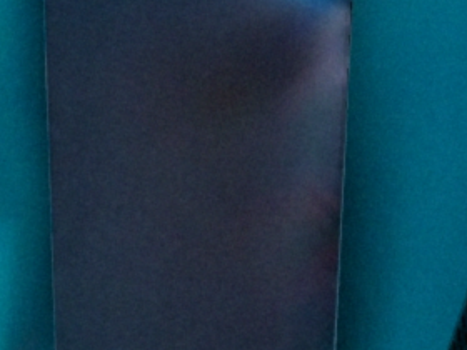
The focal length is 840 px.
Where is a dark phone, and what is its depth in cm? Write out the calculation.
Position in the image: (195, 125)
Edges: (46, 122), (346, 112)
Size in the image = √((346 − 46)² + (122 − 112)²) = 300 px
Actual size ≈ 5.3 cm
Distance from the camera = focal length × actual size ÷ size in the image = 840 × 5.3 ÷ 300 = 14.8 cm
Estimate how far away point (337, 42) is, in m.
0.144
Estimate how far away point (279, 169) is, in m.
0.152
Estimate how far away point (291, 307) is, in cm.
16.1
